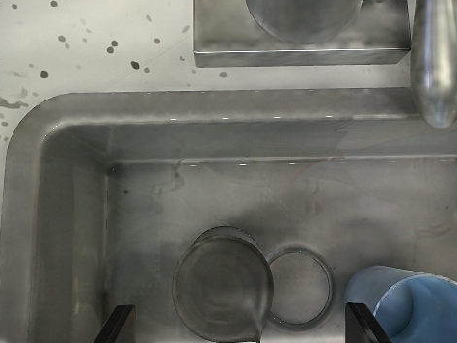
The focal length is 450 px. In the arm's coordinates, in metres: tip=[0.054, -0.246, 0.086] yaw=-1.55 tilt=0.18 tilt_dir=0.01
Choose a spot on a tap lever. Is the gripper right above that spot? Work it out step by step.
Tap lever: at (437, 17)
Going straight down, the gripper lands at: (237, 300)
Gap right in the image ≈ 0.071 m
Gap up in the image ≈ 0.106 m
Image right, in the arm's axes = (cos(yaw), sin(yaw)) = (cos(-1.55), sin(-1.55)) = (0.021, -1.000)
Image up, in the arm's axes = (-sin(yaw), cos(yaw)) = (1.000, 0.021)
Move = gap right * image right + gap up * image up = 0.071 * (0.021, -1.000) + 0.106 * (1.000, 0.021) = (0.107, -0.069) m
Goal = tip + move = (0.054, -0.246) + (0.107, -0.069) = (0.161, -0.315) m
Length of the move = sqrt(0.107^2 + (-0.069)^2) = 0.127 m
Lined up (within 0.02 m)? 0.127 >= 0.02, so no
